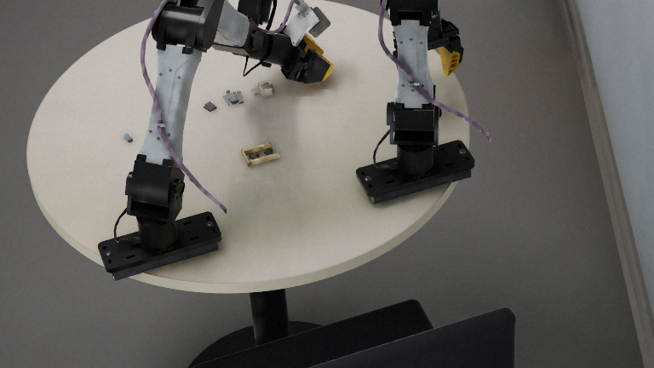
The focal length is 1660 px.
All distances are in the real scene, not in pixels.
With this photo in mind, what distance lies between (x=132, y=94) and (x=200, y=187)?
1.617ft

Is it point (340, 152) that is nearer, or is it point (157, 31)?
point (157, 31)

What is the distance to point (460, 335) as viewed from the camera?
2.437 metres

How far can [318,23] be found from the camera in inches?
119.10

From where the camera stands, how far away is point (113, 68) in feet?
10.404

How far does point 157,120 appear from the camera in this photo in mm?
2688

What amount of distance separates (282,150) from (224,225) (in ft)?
0.693

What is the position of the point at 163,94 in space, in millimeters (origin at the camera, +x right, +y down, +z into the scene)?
(-263, -144, 2686)

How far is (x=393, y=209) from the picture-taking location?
283.3 cm

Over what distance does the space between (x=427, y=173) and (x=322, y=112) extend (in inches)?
11.35

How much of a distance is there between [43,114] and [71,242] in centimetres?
34.6

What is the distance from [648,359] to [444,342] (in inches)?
48.33

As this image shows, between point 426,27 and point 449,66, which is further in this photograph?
point 449,66

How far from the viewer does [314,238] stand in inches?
109.90

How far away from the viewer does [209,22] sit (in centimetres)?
269.3

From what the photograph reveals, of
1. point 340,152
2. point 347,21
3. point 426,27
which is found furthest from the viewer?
point 347,21

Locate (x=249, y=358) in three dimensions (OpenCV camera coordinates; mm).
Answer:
(-136, 308, 2940)

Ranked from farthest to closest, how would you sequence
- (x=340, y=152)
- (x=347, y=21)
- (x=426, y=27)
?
1. (x=347, y=21)
2. (x=340, y=152)
3. (x=426, y=27)

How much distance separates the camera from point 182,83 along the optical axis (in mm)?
2686

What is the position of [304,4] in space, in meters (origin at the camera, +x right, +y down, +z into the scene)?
(-0.041, -0.327, 3.036)

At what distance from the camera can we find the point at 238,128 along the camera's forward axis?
301.7 cm

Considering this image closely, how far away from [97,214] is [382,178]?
49.5 cm

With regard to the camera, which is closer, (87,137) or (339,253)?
(339,253)
